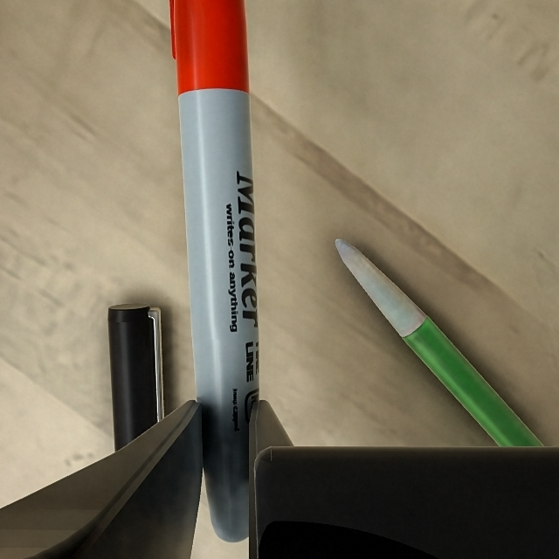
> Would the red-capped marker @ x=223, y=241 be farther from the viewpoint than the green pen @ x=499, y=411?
Nope.
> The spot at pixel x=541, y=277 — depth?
0.17 meters.
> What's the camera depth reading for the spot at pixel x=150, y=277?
0.17 meters.
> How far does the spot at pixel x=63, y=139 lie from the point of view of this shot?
0.17 meters.
